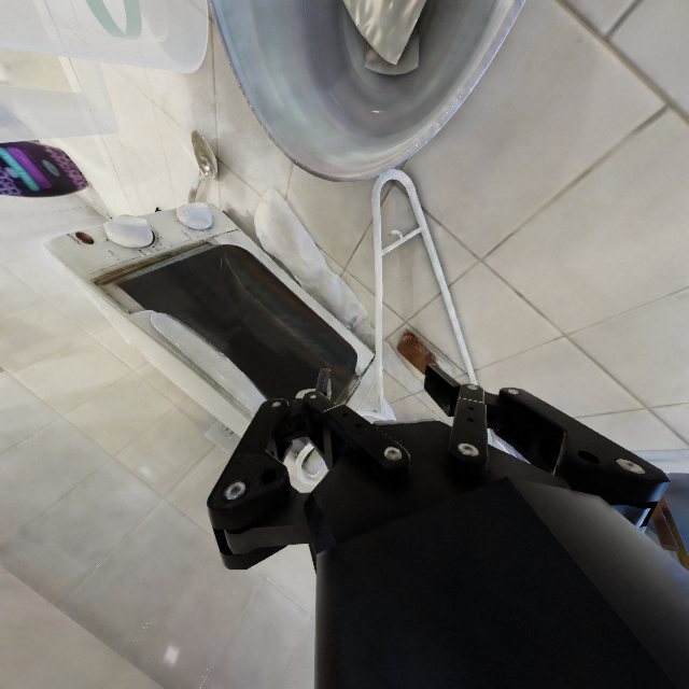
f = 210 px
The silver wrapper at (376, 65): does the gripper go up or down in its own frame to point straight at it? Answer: up
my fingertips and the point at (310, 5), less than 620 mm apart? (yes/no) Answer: yes
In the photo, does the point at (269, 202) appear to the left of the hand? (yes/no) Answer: yes
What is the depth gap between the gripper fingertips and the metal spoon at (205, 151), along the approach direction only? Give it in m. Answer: 0.193 m
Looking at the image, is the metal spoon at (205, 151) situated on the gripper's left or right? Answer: left
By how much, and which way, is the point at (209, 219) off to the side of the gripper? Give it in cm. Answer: left 19.9 cm
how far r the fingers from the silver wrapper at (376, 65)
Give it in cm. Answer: 22.4 cm
